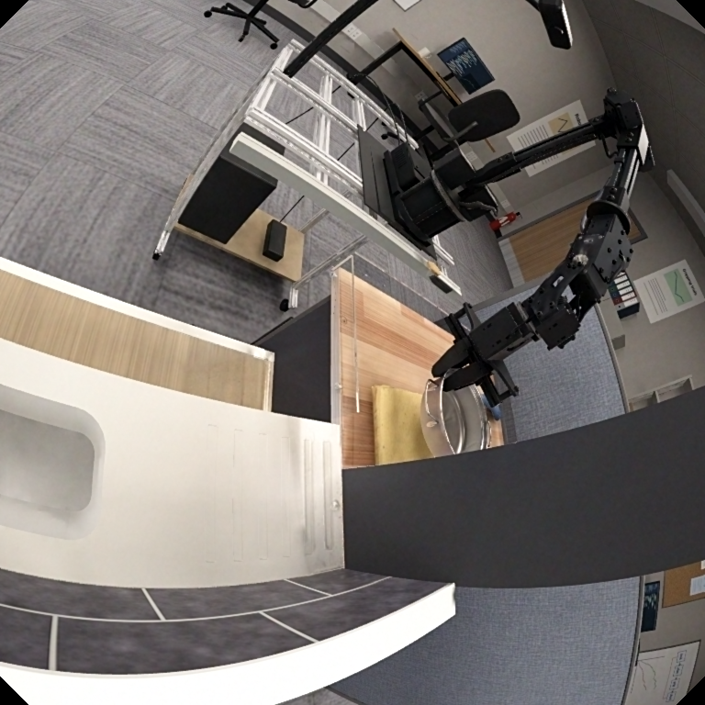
1. Depth to point (67, 112), please. I need it in centimeters. No need to be exact. Number only.
58
2. Which one is less deep in the scene, point (449, 359) or point (258, 286)?
point (449, 359)
3. Where along the depth axis is point (615, 205), counting from the camera? I need it in centimeters. No need to be exact. Number only.
20
4. Point (50, 505) closer than point (388, 311)?
Yes.
5. Give an estimate of the distance between point (50, 505) and point (388, 311). I need it in centimeters. No need to be exact. Number only.
39
6. How far would I have to move to get from point (67, 112) to point (615, 205) in a straight line? I need it in centimeters. No need to be exact. Number only.
141
